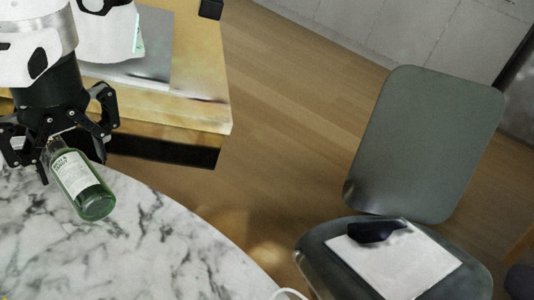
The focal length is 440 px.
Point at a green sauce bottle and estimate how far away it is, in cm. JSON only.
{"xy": [74, 164], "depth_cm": 55.0}
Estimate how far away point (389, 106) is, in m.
1.137
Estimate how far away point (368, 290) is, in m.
1.001
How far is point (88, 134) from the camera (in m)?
0.815
